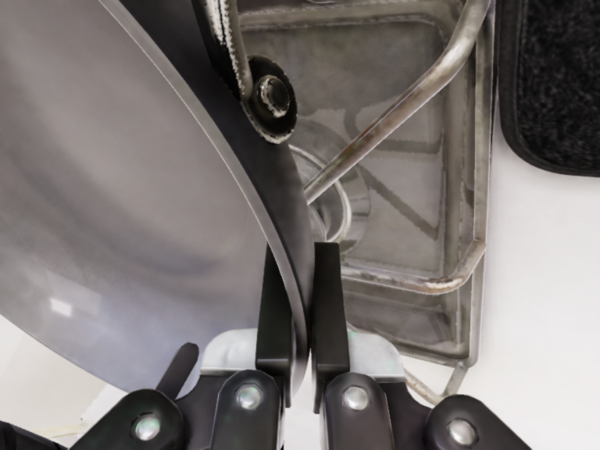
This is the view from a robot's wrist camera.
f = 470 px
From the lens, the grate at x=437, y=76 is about 138 mm away.
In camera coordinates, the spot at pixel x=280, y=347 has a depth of 99 mm.
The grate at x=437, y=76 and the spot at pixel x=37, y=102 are 141 mm apart.
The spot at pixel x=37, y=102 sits 173 mm from the camera.
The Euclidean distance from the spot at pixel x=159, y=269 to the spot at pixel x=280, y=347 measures 130 mm.
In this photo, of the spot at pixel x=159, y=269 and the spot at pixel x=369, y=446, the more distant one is the spot at pixel x=159, y=269.
